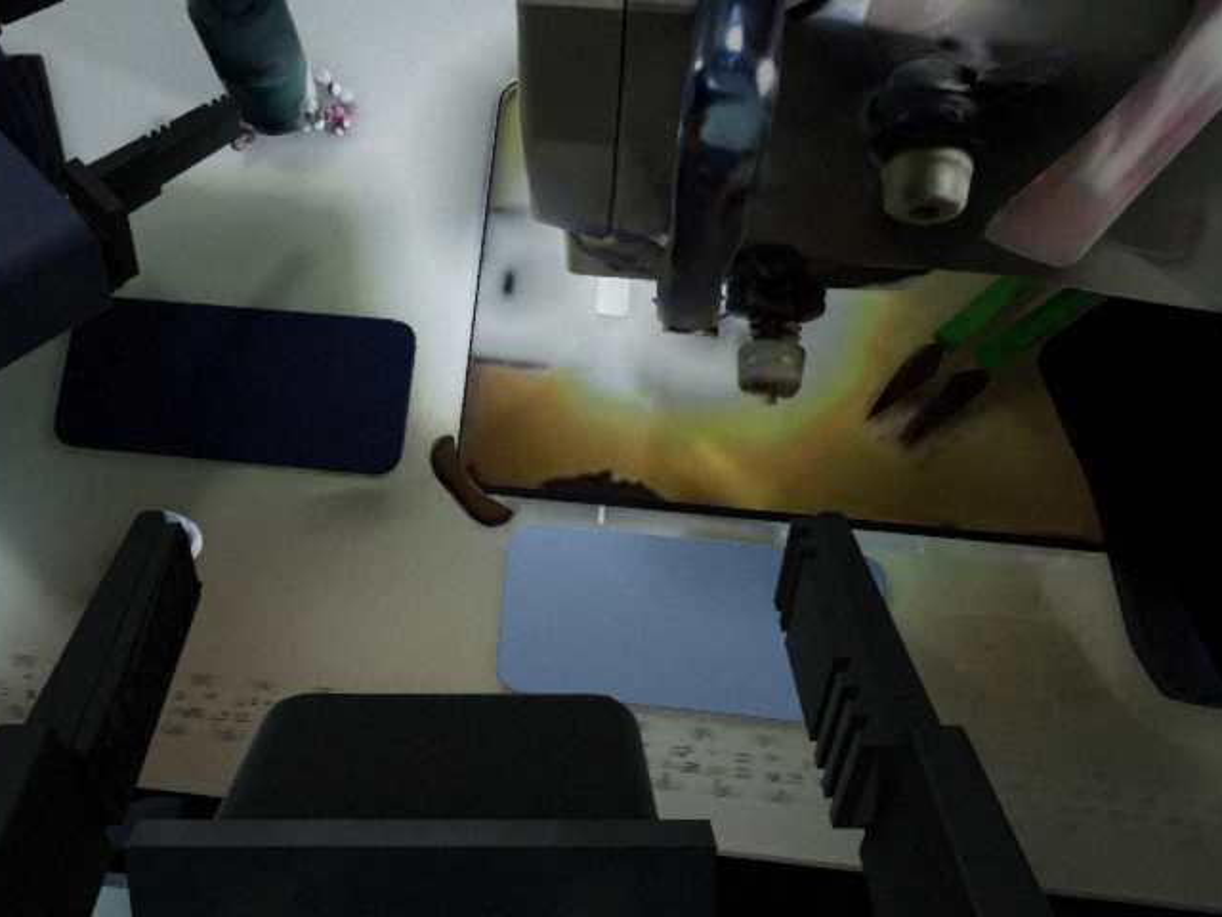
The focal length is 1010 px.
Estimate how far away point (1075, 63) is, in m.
0.190
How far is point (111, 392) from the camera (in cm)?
43.5
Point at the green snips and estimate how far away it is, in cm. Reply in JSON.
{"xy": [1043, 316], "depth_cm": 41.0}
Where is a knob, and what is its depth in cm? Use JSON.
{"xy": [768, 375], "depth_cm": 28.0}
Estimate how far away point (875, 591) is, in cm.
12.6
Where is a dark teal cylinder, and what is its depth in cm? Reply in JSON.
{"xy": [272, 50], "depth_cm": 39.9}
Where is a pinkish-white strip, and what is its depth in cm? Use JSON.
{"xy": [1043, 232], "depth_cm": 20.7}
